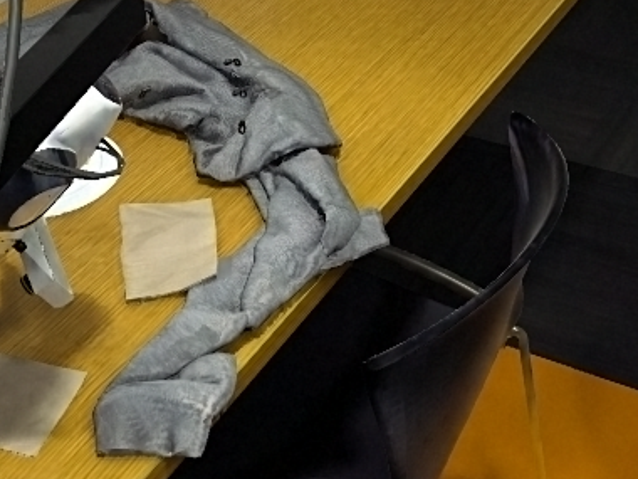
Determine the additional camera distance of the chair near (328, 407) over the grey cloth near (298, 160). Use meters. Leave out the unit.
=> 0.27
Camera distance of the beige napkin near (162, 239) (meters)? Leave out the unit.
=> 1.09
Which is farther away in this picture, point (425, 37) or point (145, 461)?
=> point (425, 37)
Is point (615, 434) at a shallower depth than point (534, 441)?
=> nope
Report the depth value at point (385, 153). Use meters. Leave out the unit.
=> 1.20
